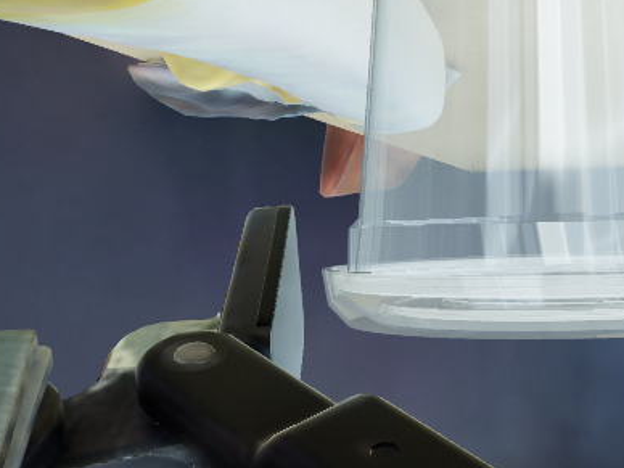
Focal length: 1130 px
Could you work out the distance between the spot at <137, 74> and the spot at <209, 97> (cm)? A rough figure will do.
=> 7 centimeters
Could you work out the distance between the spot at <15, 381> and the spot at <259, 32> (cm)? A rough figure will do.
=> 17 centimeters
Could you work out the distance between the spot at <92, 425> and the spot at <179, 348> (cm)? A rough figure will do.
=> 1 centimeter
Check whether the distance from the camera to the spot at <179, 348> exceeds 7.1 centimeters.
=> yes
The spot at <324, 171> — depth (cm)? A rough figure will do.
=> 189 centimeters
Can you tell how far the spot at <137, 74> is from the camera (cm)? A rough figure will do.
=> 72 centimeters
